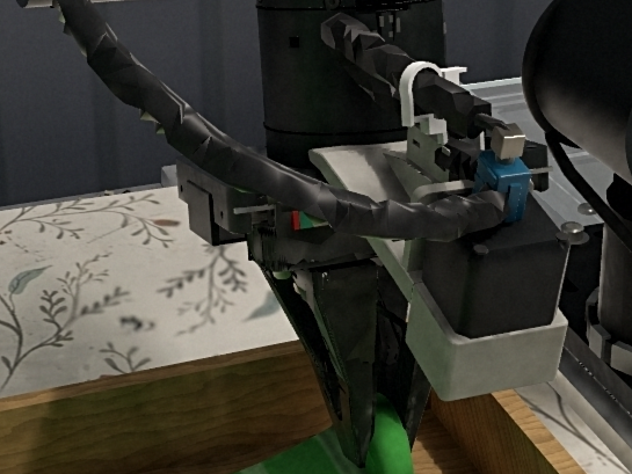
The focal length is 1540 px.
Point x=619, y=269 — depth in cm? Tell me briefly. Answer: About 55.4 cm from the camera.
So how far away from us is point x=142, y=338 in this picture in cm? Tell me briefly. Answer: 62.3 cm, roughly.
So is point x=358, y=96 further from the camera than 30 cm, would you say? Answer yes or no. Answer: Yes.
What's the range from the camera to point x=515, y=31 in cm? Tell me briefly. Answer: 87.3 cm or so.
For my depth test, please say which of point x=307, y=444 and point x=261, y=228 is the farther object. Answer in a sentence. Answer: It would be point x=307, y=444.
